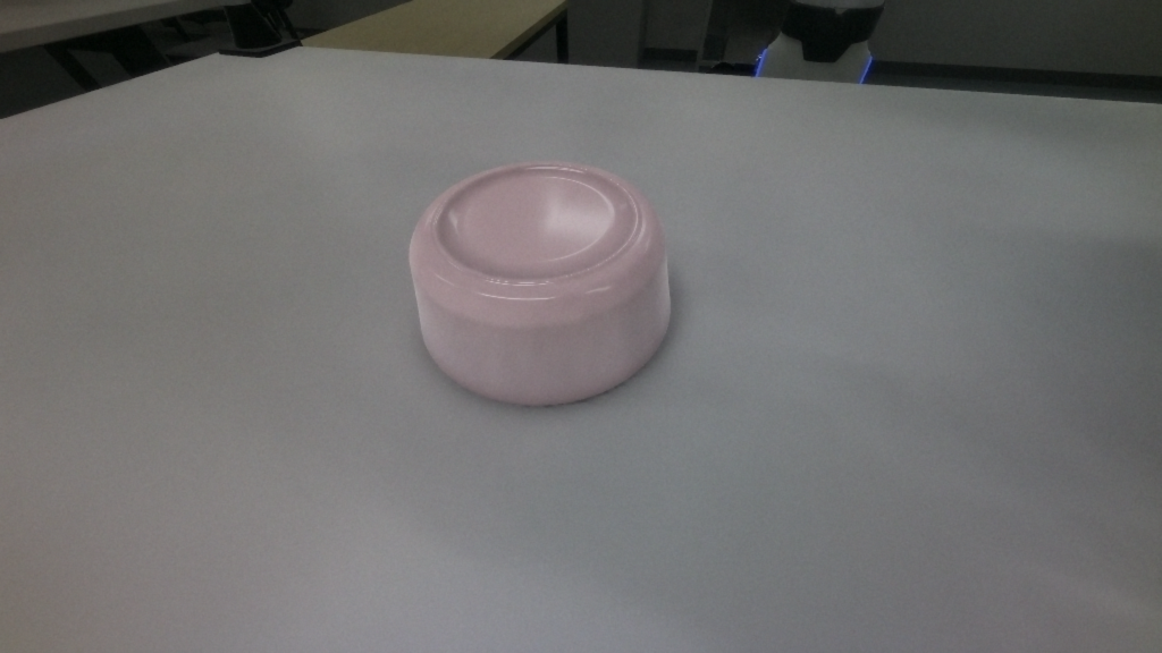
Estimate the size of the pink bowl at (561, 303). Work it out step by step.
True size ~ 9.1 cm
Edge pixels: (415, 293), (667, 272)
Size in pixels = sqrt((667 - 415)**2 + (293 - 272)**2) = 253 px
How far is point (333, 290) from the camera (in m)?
0.176
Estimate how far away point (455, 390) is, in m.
0.140
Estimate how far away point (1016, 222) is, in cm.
20.7
